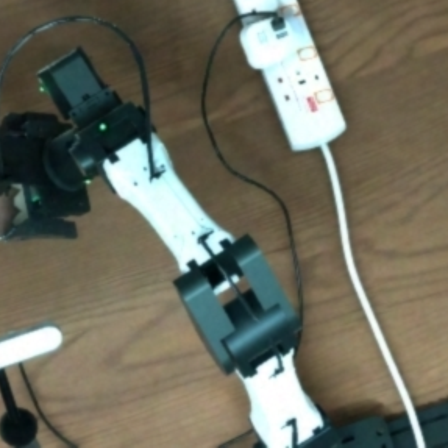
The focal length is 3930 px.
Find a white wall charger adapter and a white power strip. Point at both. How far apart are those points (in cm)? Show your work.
White wall charger adapter: pixel (269, 49), depth ≈ 440.7 cm
White power strip: pixel (298, 105), depth ≈ 442.2 cm
Gap in the image plane ≈ 7.1 cm
Depth gap = 442.2 - 440.7 = 1.5 cm
Distance = √(gap in the image plane² + depth gap²) = √(7.1² + 1.5²) = 7.3 cm
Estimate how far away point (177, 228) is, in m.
3.947
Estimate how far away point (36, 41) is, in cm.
448.1
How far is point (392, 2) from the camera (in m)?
4.479
